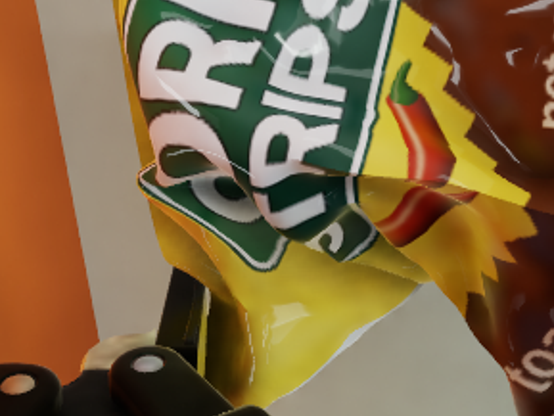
I want to know how far the chips bag at (x=530, y=102) is from the camera. Give it in mm. Number only.
Answer:
104
I want to know how far the surface at (x=482, y=324) is from the camera. Give it in mm. Number only.
Answer:
121
I want to know how far the surface at (x=110, y=89) is from the camera. Give it in mm. Number only.
Answer:
253
I want to know how far the surface at (x=549, y=100) is from the camera. Give it in mm. Number only.
Answer:
103
I want to know how far the surface at (x=413, y=213) is from the camera. Give it in mm. Number only.
Answer:
116
I want to know how far the surface at (x=31, y=321) is from the camera. Give it in mm. Number only.
Answer:
268
Given 75 mm, is the surface at (x=313, y=361) nearer the camera than that? Answer yes or no.
Answer:
No.
Distance of the surface at (x=313, y=361) relative to the chips bag at (x=530, y=102)? Give it in mm. Number only.
Answer:
60
